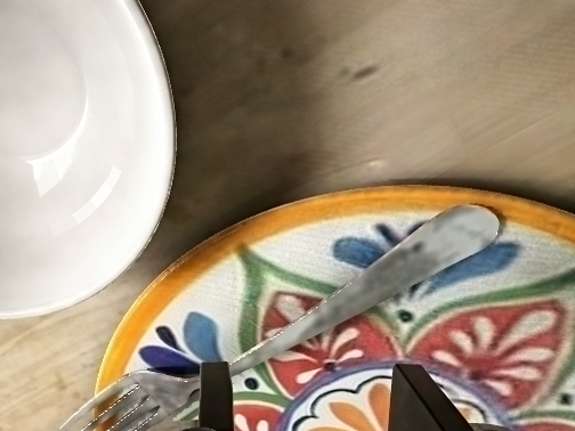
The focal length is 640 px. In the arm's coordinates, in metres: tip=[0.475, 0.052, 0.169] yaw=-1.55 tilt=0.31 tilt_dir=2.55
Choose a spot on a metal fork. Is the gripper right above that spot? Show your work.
Metal fork: at (467, 229)
Going straight down, the gripper lands at: (315, 257)
Offset right in the image ≈ 0.049 m
Offset up in the image ≈ 0.018 m
Image right, in the arm's axes = (cos(yaw), sin(yaw)) = (cos(-1.55), sin(-1.55)) = (0.021, -1.000)
Image up, in the arm's axes = (-sin(yaw), cos(yaw)) = (1.000, 0.021)
Move = offset right · image right + offset up · image up = 0.049 · (0.021, -1.000) + 0.018 · (1.000, 0.021) = (0.019, -0.049) m
Target = tip + move = (0.475, 0.052) + (0.019, -0.049) = (0.494, 0.003) m
Length of the move = √(0.019² + (-0.049)²) = 0.053 m
Lined up (within 0.02 m)? 0.053 ≥ 0.02, so no
